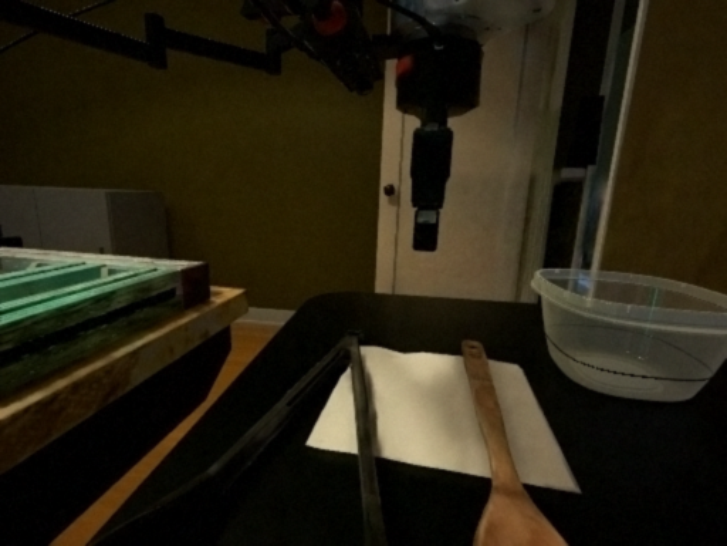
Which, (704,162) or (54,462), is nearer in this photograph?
(54,462)

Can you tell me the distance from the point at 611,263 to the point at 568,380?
3.344 feet

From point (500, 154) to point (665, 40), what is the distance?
3.474 feet

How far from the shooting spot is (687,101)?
2.889 ft

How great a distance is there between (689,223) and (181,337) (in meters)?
1.084

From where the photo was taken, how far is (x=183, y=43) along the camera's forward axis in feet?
2.137

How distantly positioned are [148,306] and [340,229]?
1.997 m

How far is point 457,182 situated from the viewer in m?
2.088

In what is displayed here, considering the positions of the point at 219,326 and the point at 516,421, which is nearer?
the point at 516,421

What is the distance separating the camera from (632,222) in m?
1.064

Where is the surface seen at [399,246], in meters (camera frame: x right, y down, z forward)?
(0.220, -0.160, 2.203)

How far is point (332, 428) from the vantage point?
25.7cm

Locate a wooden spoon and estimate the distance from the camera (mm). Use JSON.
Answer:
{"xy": [517, 519], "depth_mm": 179}

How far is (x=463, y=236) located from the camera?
2149 mm

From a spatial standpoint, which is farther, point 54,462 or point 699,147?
point 699,147

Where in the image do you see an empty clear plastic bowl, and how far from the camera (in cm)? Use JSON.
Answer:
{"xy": [676, 337], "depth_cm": 27.8}

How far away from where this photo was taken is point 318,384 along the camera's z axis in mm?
310

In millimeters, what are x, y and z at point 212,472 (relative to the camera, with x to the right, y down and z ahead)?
(-78, 103, 186)

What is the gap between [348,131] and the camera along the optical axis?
84.30 inches
